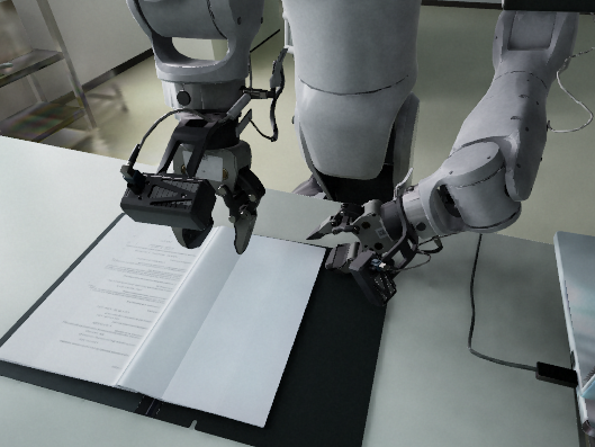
distance camera to the black folder seen at (181, 347) = 55.9 cm
depth offset the spot at (264, 313) relative to the spot at (271, 121) = 12.3 cm
depth of the spot at (520, 180) = 50.3 cm
d(the black folder seen at (181, 347), the spot at (327, 220)) = 26.6 cm
the spot at (237, 242) camera range = 46.0 cm
camera-to-spot at (55, 351) distance = 56.9 cm
3D distance between the spot at (271, 121) and the spot at (55, 351) = 40.9 cm
